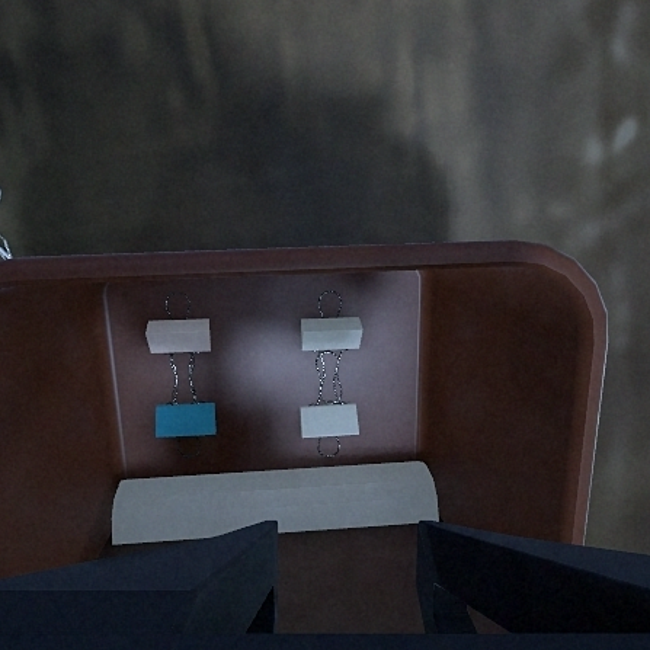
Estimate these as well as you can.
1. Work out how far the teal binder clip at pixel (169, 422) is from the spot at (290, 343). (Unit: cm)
4.9 cm
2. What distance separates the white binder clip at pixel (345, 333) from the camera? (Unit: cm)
19.8 cm
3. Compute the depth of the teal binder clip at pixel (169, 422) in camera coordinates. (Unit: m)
0.200 m
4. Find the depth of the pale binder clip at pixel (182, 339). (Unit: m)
0.193 m
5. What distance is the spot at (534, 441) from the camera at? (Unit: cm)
14.4 cm
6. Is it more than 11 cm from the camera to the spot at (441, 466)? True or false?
true
